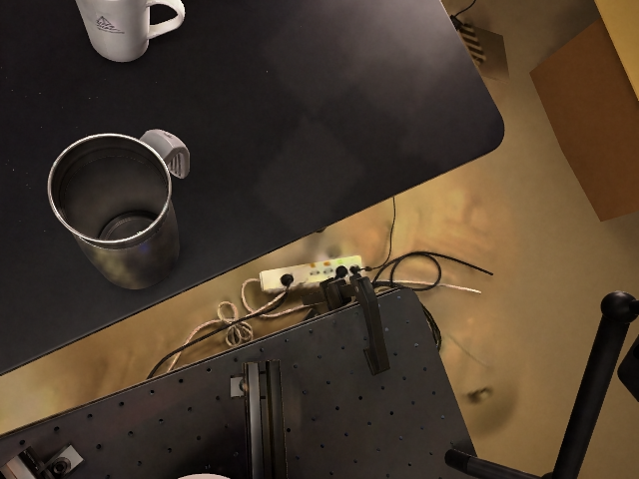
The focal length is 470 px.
What's the camera's distance to the spot at pixel (443, 32)? -> 75.8 cm
If I'm looking through this camera, how far away is the silver metal jug seen at (138, 253)? -> 38.9 cm
the camera and the spot at pixel (497, 112) less than 120 cm apart? -> yes
Could you work out the distance between the spot at pixel (396, 294) and the silver metal jug seen at (138, 253)? -> 32.5 cm
The spot at pixel (13, 69) is how far from the camera? -> 55.8 cm
Give me the direct distance from the spot at pixel (443, 32) to the spot at pixel (345, 153). -> 28.6 cm
Tell me how far into the scene the spot at pixel (60, 269) sits, measured from the camera. -> 52.7 cm
please estimate depth for the spot at pixel (396, 294) -> 59.1 cm
